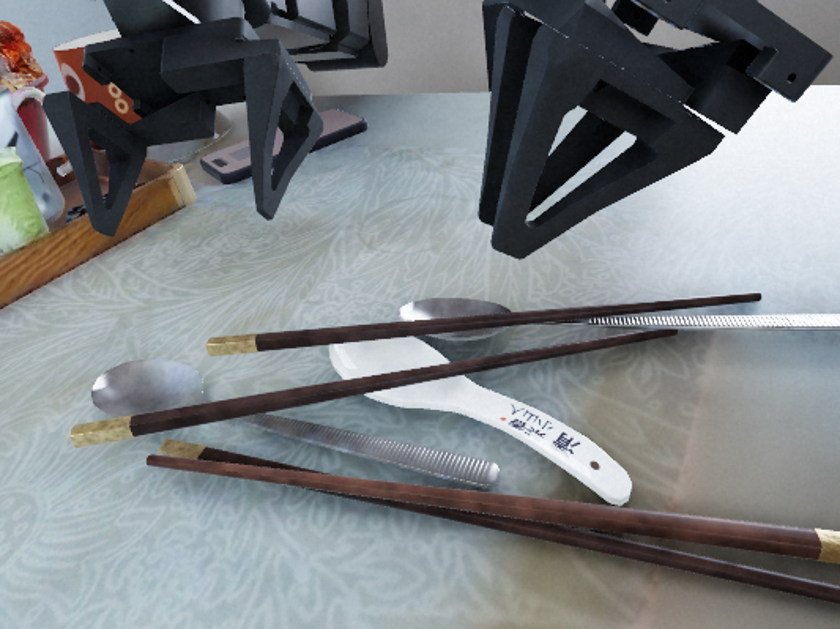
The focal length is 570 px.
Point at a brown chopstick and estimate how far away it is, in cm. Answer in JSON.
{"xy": [489, 319], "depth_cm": 25.5}
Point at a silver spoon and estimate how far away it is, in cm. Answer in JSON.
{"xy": [795, 320], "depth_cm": 23.6}
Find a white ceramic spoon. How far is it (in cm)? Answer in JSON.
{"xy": [445, 393], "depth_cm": 23.6}
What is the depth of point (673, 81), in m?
0.168
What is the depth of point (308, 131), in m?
0.340
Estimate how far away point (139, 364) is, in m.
0.287
